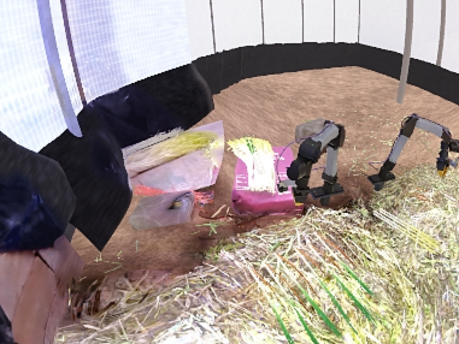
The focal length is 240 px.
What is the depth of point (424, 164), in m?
1.474
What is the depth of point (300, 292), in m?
0.792
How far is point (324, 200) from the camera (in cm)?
129.0
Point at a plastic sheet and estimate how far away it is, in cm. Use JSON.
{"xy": [205, 158], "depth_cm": 185.3}
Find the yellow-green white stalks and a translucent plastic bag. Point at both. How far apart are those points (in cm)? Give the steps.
Yellow-green white stalks: pixel (253, 177), depth ≈ 128.0 cm
Translucent plastic bag: pixel (163, 213), depth ≈ 125.2 cm
Gap across the image ≈ 52.6 cm
Depth gap = 128.0 − 125.2 = 2.8 cm
Total distance = √(gap across the image² + depth gap²) = √(52.6² + 2.8²) = 52.7 cm
